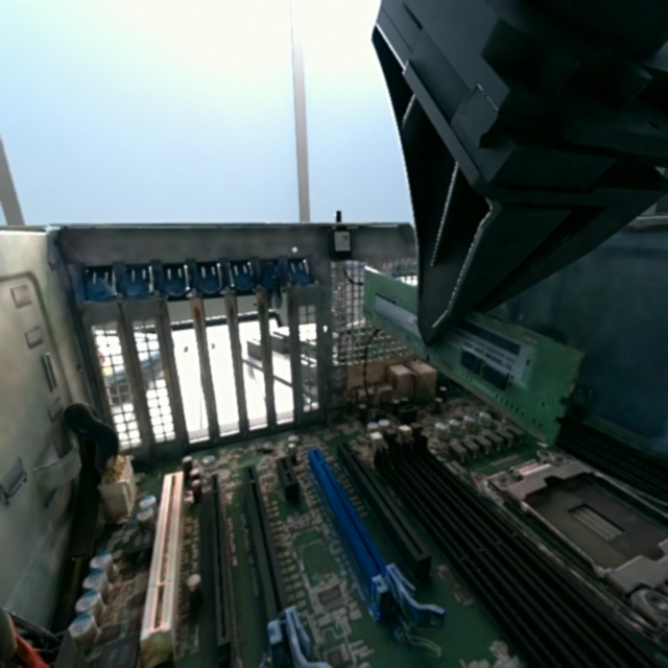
estimated 3D distance, the green ram module @ column 502, row 351 to the spot at pixel column 84, row 564	7.6 inches
the green ram module @ column 502, row 351 z-depth	4.2 inches
closest between the spot at pixel column 277, row 505 and the spot at pixel column 599, row 576	the spot at pixel column 599, row 576
the spot at pixel column 596, row 564 vs the spot at pixel column 622, row 166 nearer	the spot at pixel column 622, row 166
distance from the spot at pixel column 474, row 205 to the spot at pixel column 565, row 328	8.4 inches
